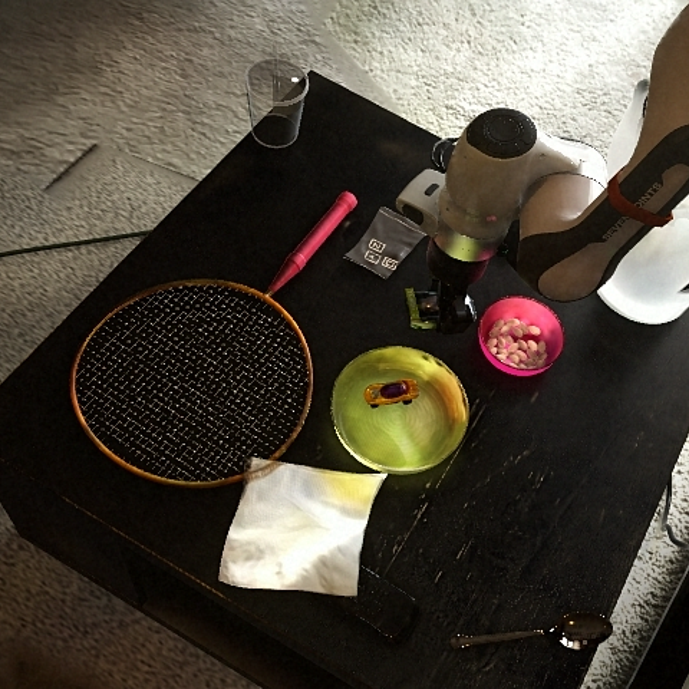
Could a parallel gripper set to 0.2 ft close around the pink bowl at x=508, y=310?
nope
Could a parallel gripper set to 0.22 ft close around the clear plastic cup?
nope
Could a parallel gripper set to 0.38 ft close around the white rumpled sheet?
nope
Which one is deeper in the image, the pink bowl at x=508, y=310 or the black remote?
the pink bowl
